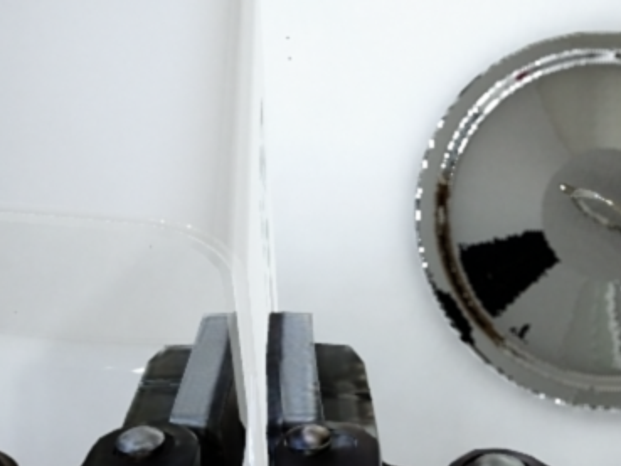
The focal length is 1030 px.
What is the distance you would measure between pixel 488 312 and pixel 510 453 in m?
0.15

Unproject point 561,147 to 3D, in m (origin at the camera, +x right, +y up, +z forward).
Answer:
(0.066, 0.022, 0.268)

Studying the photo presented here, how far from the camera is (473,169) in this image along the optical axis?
0.27 meters

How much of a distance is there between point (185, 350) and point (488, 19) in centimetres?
15.9

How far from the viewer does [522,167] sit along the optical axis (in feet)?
0.88

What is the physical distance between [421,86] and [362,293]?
5.8cm

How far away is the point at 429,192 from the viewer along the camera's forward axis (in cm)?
26.9

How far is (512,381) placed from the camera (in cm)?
26.3

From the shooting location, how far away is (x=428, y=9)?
0.912 ft

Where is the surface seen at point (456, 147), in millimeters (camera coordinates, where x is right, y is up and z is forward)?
(39, 23, 271)

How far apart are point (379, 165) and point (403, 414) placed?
2.56 inches

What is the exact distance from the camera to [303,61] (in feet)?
0.91

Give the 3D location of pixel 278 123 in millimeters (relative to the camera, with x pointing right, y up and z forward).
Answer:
(-9, 29, 276)

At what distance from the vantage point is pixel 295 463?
11.4 cm

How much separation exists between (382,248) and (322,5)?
68mm

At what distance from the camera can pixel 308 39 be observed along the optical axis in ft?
0.91

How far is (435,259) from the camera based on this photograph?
26.7 centimetres

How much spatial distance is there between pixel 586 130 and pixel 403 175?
0.162 ft
